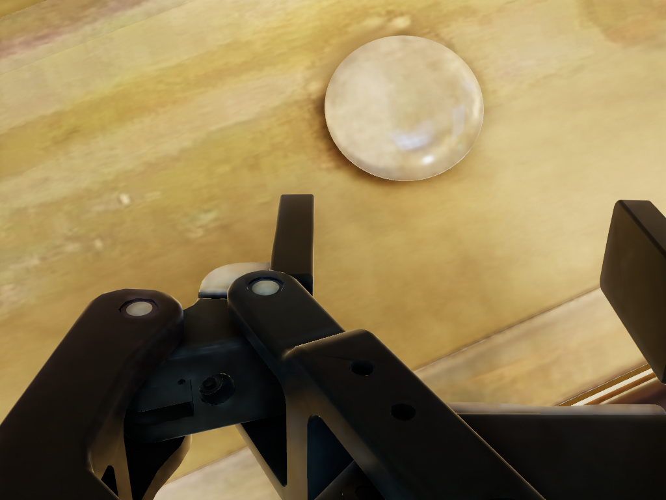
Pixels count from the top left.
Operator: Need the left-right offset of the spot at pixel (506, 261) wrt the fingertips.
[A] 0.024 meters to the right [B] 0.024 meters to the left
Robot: A
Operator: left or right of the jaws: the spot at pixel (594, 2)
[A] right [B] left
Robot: A
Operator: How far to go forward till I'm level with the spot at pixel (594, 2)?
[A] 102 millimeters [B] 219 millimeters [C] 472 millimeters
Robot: A
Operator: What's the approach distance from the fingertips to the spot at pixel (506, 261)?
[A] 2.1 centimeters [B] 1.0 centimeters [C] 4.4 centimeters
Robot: C
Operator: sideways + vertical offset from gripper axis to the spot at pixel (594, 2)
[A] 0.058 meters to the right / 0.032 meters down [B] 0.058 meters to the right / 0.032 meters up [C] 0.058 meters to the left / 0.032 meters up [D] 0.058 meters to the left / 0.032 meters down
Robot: B
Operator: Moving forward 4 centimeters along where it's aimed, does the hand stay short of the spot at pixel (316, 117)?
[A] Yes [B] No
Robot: A
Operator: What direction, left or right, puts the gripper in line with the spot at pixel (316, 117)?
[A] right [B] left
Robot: B
